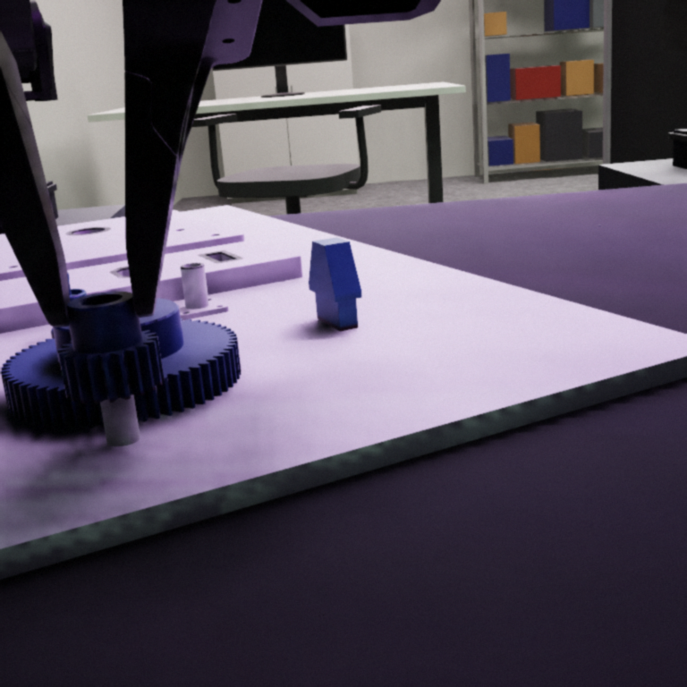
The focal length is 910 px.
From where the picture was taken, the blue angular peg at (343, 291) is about 0.28 m away.
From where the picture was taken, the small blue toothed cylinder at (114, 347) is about 0.20 m away.
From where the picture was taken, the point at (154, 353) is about 0.20 m away.
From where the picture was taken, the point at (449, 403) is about 0.22 m away.
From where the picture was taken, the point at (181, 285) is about 0.34 m away.
